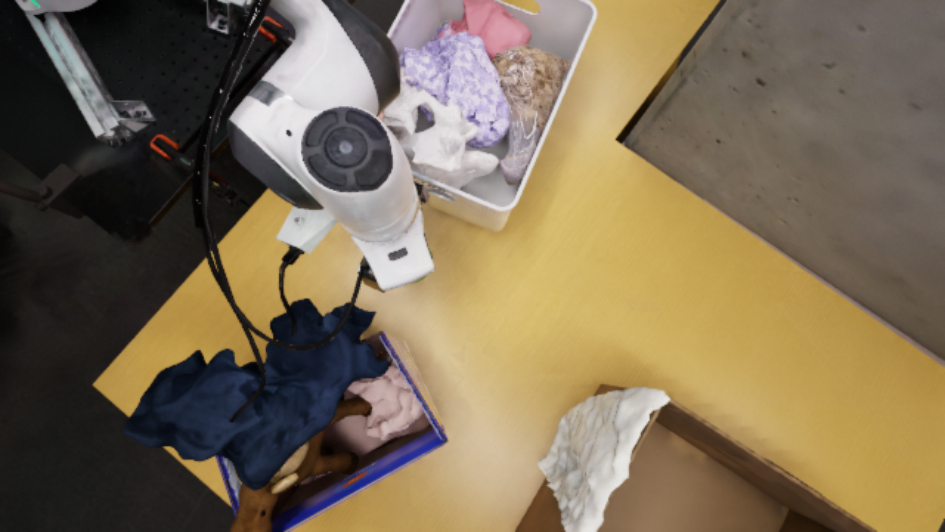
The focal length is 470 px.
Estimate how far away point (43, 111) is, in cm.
79.1
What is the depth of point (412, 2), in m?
0.76
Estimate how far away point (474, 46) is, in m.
0.76
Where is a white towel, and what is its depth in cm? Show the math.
Pixel: (598, 452)
Edges: (561, 510), (626, 388)
Size in the image = sqrt((626 - 561)**2 + (510 - 388)**2) = 138 px
Actual size ~ 17.7 cm
Depth = focal length * actual size / size in the image = 470 * 17.7 / 138 = 60.3 cm
